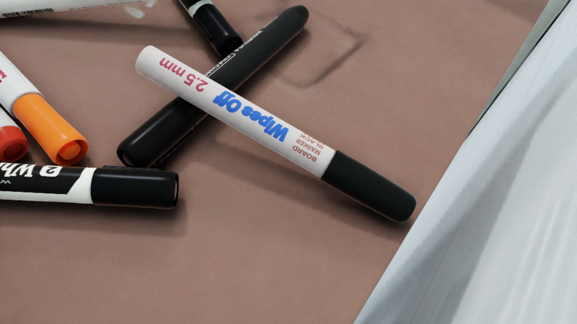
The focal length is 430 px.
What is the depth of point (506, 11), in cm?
33.2
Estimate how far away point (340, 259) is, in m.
0.19
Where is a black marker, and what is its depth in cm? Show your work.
Location: (17, 179)
Endpoints: (46, 201), (48, 165)
Span in pixels = sqrt((48 - 46)**2 + (201 - 165)**2) = 36 px
Physical span ~ 1.5 cm
Distance = focal length * physical span / span in pixels = 430 * 1.5 / 36 = 17.9 cm
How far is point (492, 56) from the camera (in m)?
0.29
